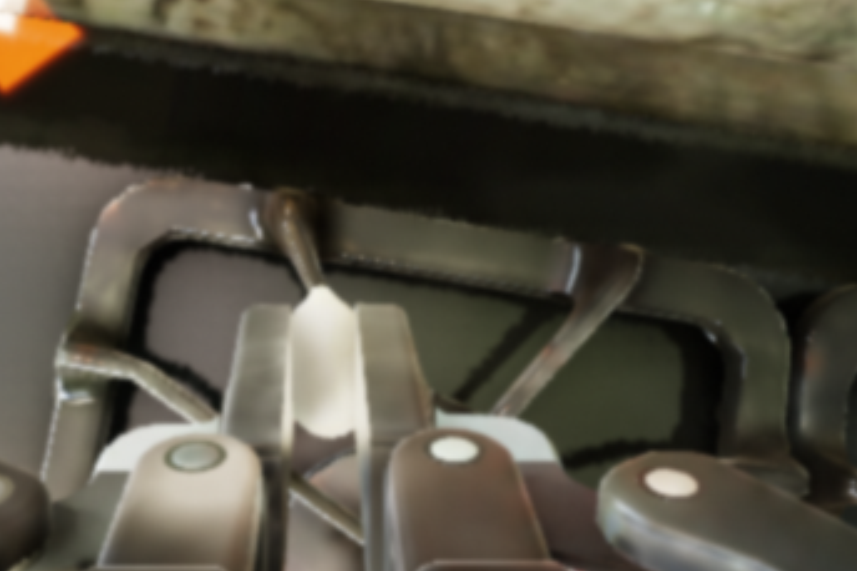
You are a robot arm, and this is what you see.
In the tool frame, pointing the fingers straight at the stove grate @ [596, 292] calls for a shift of 8 cm right and 5 cm down.
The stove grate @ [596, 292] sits 19 cm from the gripper's fingertips.
